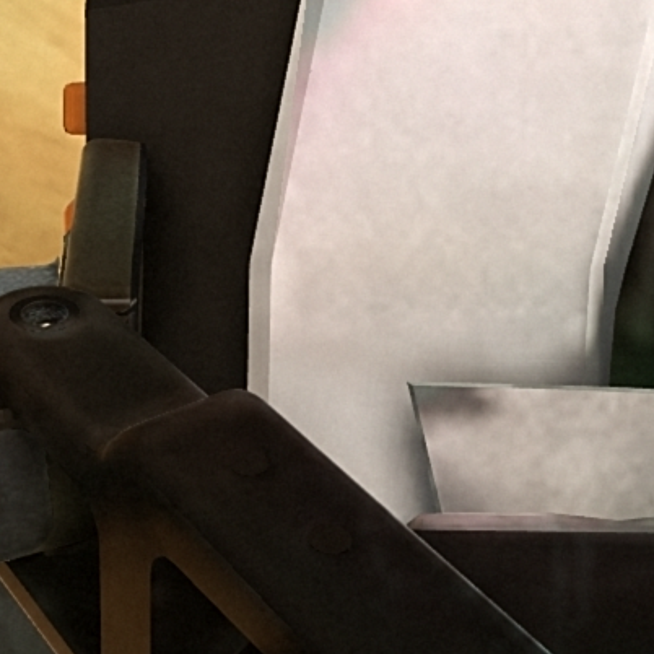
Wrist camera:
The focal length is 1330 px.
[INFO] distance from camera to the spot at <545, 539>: 3.7 inches
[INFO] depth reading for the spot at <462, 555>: 3.6 inches
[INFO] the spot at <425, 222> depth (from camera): 5.1 inches
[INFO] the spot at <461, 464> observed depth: 4.9 inches
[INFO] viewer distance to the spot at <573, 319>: 5.3 inches
